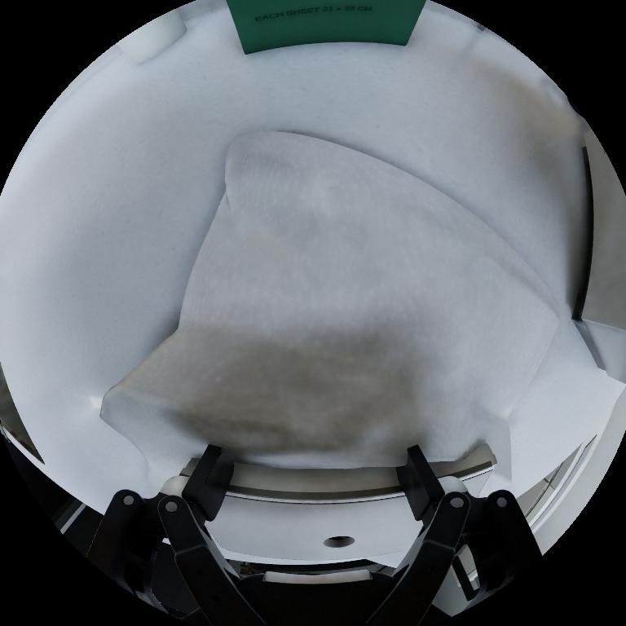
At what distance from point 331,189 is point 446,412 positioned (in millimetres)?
116

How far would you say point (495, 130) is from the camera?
0.086 m

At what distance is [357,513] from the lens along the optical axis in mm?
85

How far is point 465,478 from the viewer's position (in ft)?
0.270

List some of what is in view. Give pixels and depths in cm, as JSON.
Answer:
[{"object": "white cloth", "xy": [294, 298], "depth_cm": 8.0}]

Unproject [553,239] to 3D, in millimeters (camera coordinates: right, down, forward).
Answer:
(179, -55, 98)

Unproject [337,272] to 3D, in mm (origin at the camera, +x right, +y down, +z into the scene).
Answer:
(9, -15, 82)

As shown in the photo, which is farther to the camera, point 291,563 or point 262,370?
point 291,563

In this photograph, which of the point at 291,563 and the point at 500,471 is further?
the point at 291,563

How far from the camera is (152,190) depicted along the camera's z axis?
0.093m

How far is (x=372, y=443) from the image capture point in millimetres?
83

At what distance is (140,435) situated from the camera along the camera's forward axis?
8.8 cm

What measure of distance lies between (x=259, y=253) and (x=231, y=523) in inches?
5.82

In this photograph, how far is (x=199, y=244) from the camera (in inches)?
3.90

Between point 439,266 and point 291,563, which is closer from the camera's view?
point 439,266

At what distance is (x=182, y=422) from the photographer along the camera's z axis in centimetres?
7.4

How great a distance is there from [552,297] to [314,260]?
0.163 meters

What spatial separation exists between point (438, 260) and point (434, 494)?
9.3cm
